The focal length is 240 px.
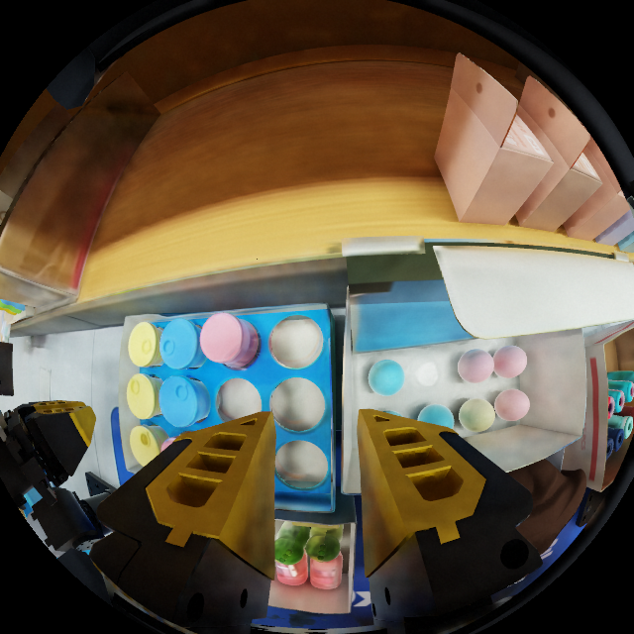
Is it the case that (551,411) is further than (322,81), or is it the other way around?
(322,81)

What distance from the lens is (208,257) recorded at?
132 millimetres

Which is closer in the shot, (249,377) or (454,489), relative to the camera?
(454,489)

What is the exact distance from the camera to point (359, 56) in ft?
0.612

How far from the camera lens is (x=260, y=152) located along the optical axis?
0.491 ft

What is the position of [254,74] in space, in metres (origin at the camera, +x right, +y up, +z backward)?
(-0.084, 0.325, -0.205)

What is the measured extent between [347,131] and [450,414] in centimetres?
23.0

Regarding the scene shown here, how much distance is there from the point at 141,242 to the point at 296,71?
26.6 centimetres

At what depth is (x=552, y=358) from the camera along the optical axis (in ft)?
0.459

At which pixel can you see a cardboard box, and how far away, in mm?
(46, 264), 115 mm

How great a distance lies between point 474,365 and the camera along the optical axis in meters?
0.168

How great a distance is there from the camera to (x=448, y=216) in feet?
0.378

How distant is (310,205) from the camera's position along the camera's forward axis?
0.129 meters

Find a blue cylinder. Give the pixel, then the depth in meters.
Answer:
(172,343), 0.201 meters

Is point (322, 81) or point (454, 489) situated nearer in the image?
point (454, 489)

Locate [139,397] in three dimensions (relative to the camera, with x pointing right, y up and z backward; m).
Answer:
(-0.183, -0.083, -0.195)

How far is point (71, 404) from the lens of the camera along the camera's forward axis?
0.145 meters

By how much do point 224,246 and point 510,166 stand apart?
15.3 cm

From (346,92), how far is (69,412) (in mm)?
377

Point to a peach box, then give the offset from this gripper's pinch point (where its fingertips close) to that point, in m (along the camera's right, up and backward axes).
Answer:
(499, 163), offset (0.076, 0.102, 0.022)

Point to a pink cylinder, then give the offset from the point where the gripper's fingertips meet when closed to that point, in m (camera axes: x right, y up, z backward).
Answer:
(241,340), offset (-0.059, 0.021, -0.096)
